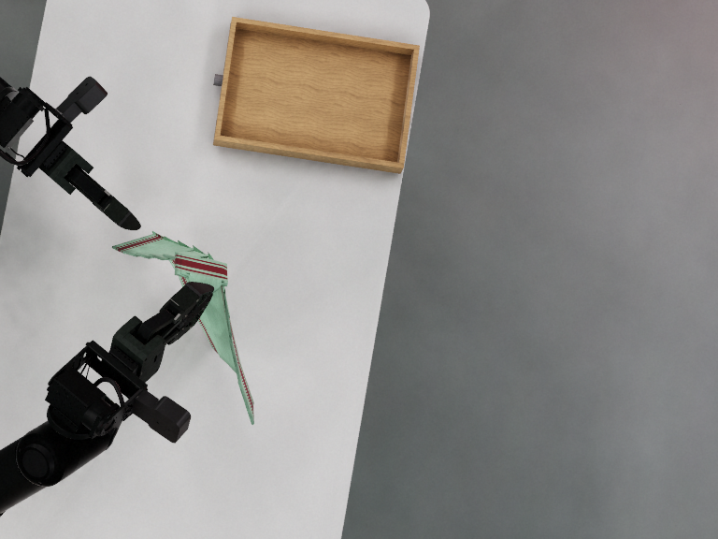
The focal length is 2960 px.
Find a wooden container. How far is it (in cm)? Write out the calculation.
Location: (318, 116)
Endpoints: (214, 79), (411, 109)
Size in the image = √((411 − 214)² + (109 − 79)²) = 199 px
Actual size ≈ 31.3 cm
Depth = focal length × actual size ÷ size in the image = 2960 × 31.3 ÷ 199 = 465.6 cm
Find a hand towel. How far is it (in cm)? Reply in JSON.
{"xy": [195, 264], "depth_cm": 407.2}
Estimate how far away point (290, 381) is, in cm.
456.9
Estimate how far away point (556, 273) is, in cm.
545.2
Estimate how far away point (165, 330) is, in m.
3.955
